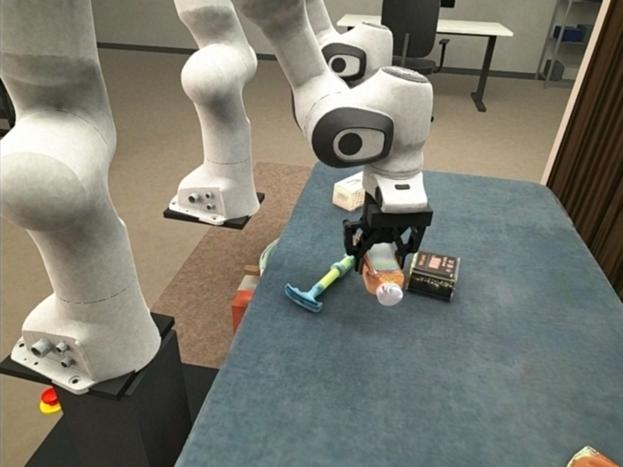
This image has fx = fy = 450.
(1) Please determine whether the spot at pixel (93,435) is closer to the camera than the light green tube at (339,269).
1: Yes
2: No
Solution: 1
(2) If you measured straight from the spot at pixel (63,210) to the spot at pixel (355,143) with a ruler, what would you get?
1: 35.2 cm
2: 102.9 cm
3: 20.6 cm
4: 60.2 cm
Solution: 1
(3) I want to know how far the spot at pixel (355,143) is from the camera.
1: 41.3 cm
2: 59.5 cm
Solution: 2
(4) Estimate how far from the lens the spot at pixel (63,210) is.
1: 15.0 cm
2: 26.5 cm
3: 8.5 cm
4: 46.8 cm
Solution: 4
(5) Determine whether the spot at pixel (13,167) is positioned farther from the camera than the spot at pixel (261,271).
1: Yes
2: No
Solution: 2
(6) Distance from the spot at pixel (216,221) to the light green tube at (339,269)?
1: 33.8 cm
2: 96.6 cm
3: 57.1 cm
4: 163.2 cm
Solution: 1
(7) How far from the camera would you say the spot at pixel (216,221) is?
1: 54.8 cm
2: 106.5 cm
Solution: 2
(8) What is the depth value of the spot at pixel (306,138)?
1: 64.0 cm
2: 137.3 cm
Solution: 1
